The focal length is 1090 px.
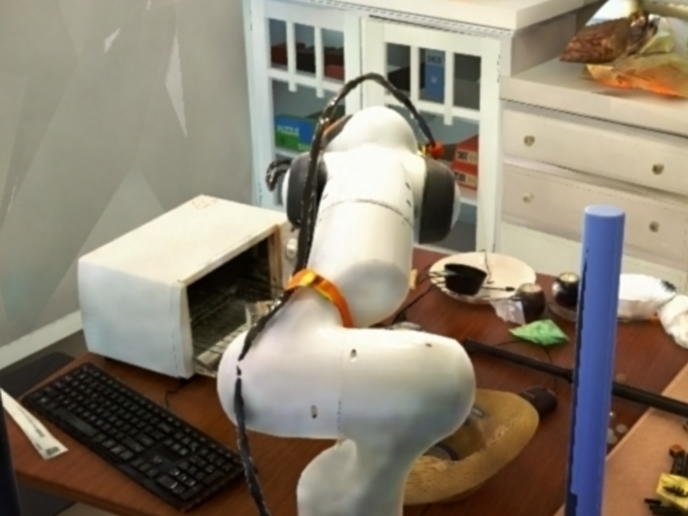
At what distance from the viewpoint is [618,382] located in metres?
1.846

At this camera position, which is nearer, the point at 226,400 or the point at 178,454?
the point at 226,400

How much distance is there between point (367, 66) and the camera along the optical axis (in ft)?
12.054

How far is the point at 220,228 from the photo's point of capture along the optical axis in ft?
6.778

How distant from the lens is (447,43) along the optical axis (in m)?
3.463

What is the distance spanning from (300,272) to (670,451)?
855mm

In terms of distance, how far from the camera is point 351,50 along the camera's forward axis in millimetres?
3740

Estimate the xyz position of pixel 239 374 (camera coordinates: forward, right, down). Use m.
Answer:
(1.066, -0.100, 0.112)

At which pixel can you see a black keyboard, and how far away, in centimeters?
[151, 428], 179.7 centimeters

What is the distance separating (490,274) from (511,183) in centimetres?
125.8

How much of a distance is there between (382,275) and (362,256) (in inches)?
1.12

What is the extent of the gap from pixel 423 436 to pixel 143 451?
807mm

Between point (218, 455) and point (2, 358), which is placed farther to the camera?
point (2, 358)

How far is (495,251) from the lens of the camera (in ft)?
12.003

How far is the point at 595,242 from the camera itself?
74.8 centimetres

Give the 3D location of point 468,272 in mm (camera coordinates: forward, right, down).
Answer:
(2211, 254, 30)

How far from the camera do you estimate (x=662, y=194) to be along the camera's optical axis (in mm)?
3187

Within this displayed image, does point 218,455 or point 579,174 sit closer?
point 218,455
